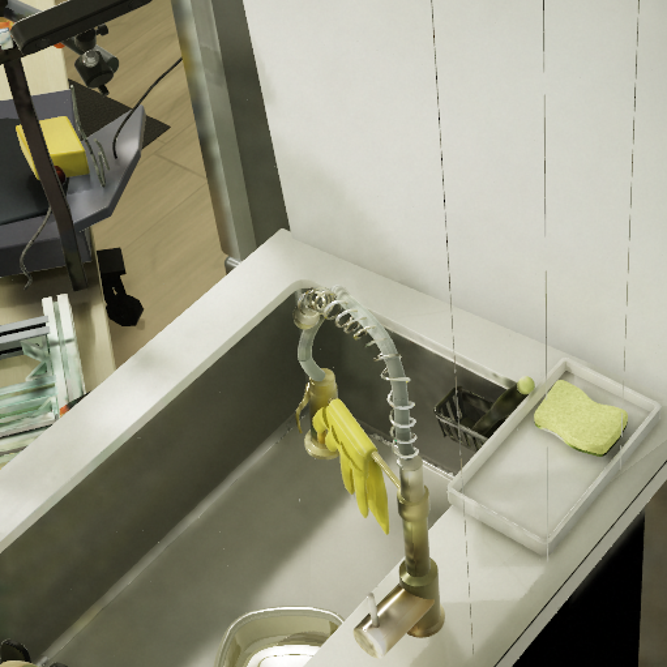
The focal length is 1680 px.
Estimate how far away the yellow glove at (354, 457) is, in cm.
188.8
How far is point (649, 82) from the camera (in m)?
1.73
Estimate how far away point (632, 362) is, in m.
2.06
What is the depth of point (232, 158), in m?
2.41
